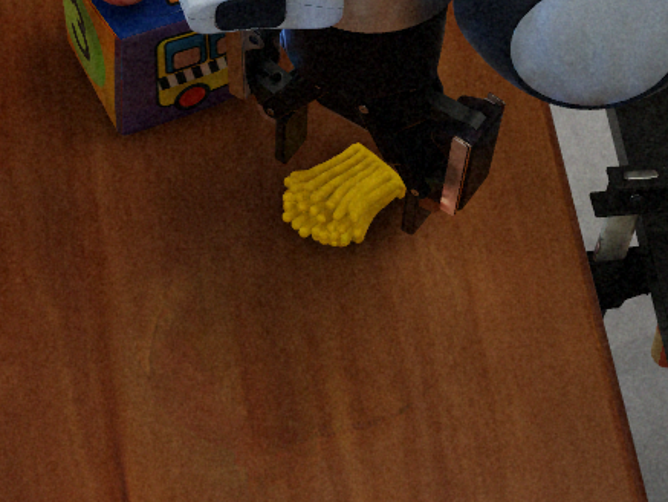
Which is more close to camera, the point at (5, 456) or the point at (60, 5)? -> the point at (5, 456)
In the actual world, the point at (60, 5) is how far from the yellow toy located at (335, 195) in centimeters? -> 21 cm
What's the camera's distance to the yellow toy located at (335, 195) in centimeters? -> 103 cm
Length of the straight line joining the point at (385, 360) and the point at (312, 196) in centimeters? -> 9 cm
